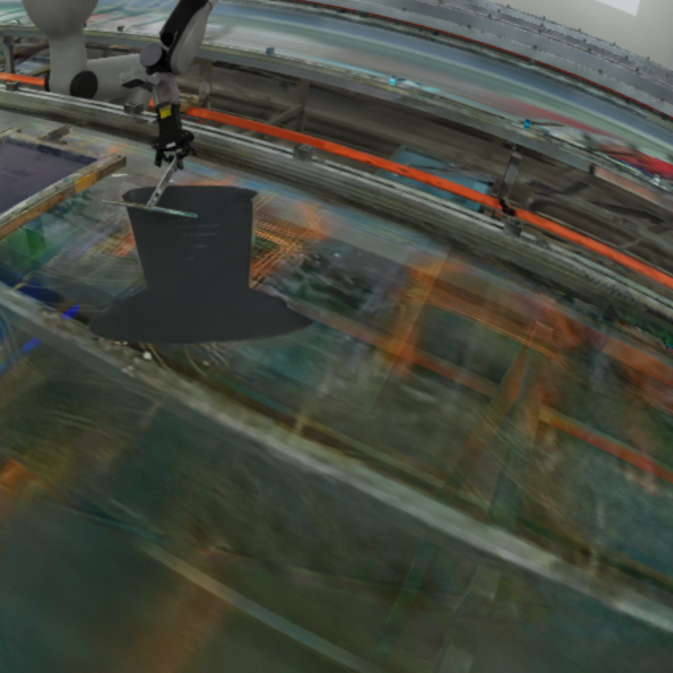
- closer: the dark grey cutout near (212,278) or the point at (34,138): the dark grey cutout near (212,278)
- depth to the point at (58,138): 1.132 m
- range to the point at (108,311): 0.763 m
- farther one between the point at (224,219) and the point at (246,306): the point at (224,219)
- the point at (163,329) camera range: 0.756 m
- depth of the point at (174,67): 1.055 m
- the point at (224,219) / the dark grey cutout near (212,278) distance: 0.190 m
